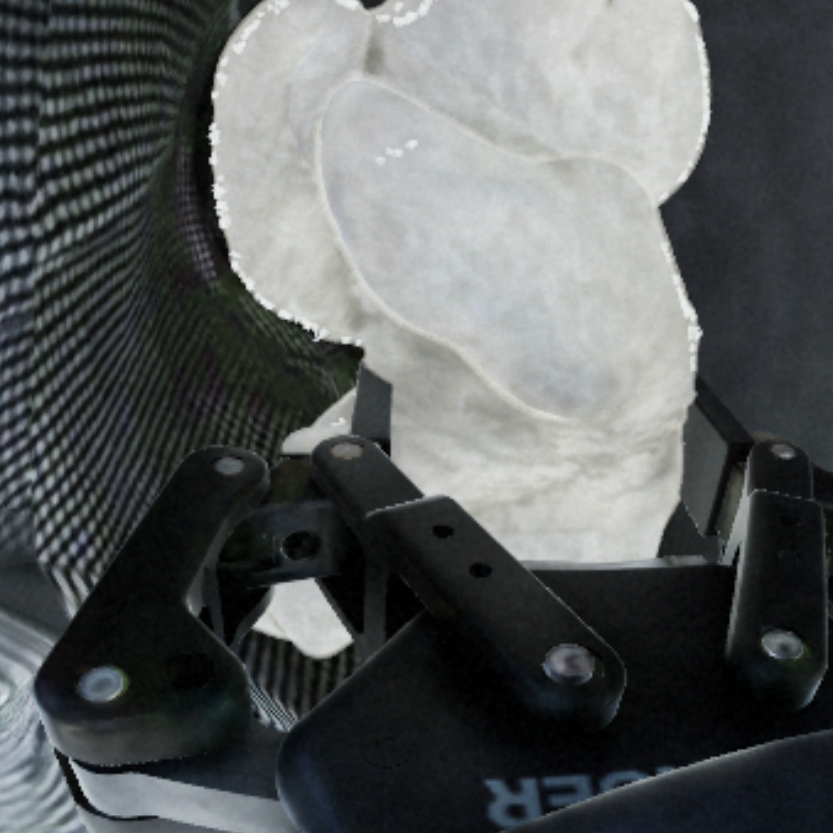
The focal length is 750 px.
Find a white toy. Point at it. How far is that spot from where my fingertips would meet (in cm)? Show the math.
Where the fingertips would meet: at (525, 395), depth ~ 17.0 cm
White toy: at (514, 359), depth ~ 10.5 cm
Ahead = object depth - fingertip depth = 10.5 - 17.0 = -6.5 cm
Right of the fingertips ~ -1.6 cm
Down from the fingertips ~ -1.0 cm
Distance = sqrt(ahead**2 + right**2 + down**2) = sqrt((-6.5)**2 + (-1.6)**2 + (-1.0)**2) = 6.8 cm
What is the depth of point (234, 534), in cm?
11.3
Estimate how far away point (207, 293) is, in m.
0.451
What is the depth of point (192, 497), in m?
0.106
